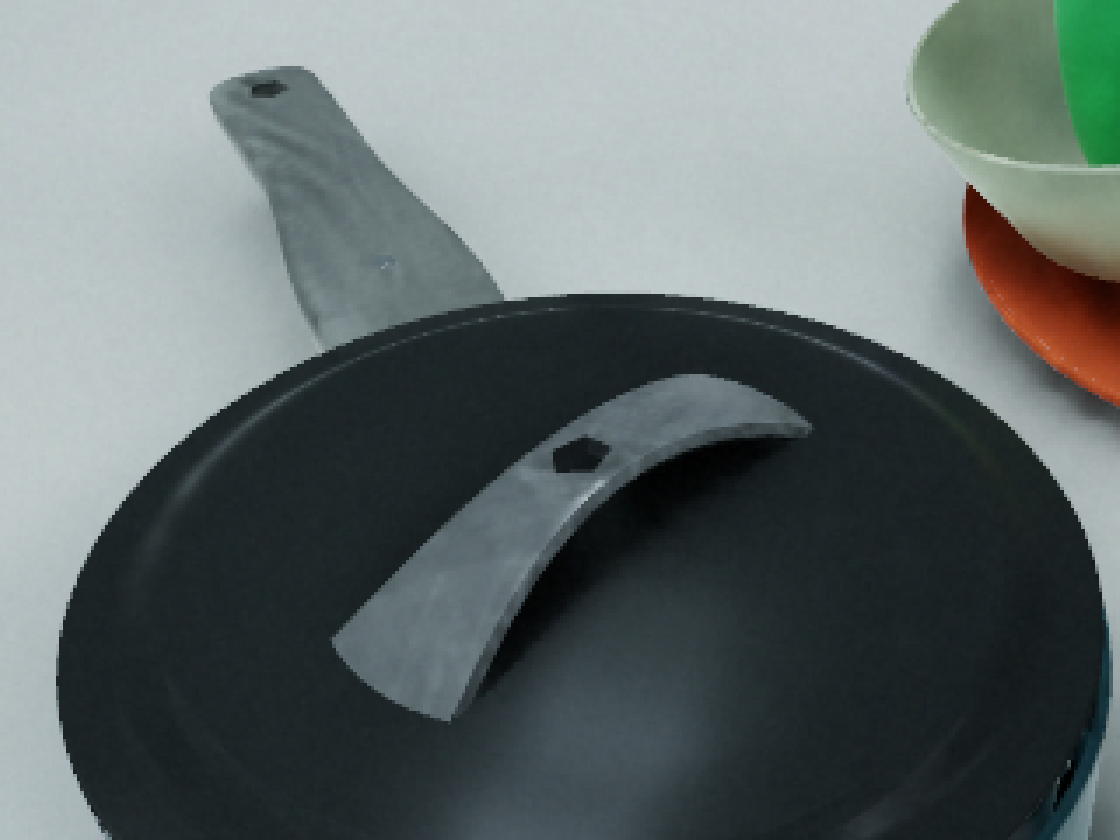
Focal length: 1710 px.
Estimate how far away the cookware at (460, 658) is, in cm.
17.8
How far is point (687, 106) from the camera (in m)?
0.336
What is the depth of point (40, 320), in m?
0.277
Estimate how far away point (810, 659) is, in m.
0.171
